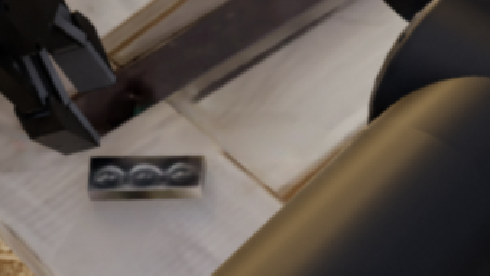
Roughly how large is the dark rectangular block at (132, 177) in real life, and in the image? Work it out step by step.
Physical size ≈ 7.9 cm
Endpoints: (88, 178), (205, 177)
Apparent size = √((205 - 88)² + (178 - 177)²) = 117 px
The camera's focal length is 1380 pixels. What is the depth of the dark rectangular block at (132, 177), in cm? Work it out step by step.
Depth = focal length · physical size / apparent size = 1380 · 7.9 / 117 = 93.2 cm
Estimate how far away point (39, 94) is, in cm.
82.8
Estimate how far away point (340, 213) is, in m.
0.455
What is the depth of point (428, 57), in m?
0.507
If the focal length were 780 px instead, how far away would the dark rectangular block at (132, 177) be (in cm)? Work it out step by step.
Depth = focal length · physical size / apparent size = 780 · 7.9 / 117 = 52.7 cm
